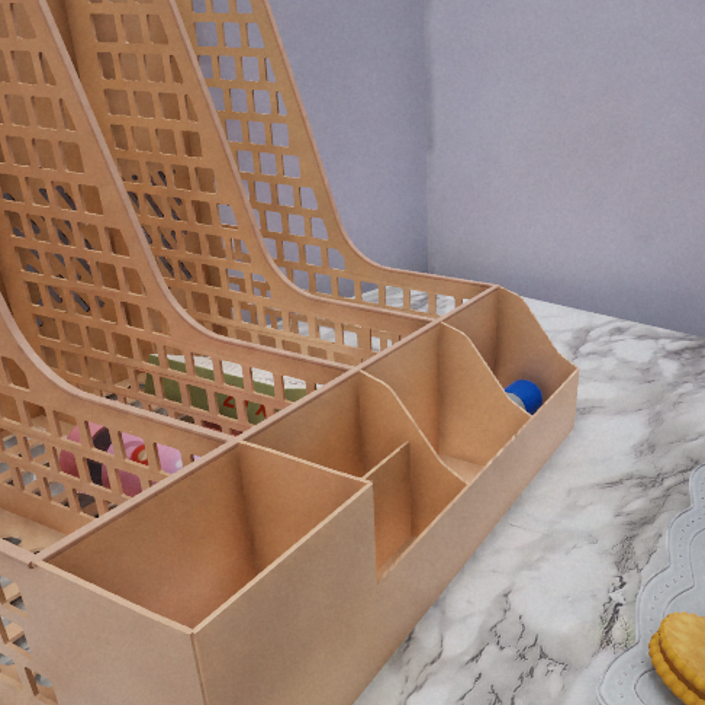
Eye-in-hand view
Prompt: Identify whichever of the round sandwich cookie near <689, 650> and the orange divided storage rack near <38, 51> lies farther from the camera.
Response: the orange divided storage rack

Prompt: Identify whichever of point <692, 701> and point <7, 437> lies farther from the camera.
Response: point <7, 437>

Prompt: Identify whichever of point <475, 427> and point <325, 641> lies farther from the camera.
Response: point <475, 427>

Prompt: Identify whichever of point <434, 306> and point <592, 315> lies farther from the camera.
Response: point <592, 315>

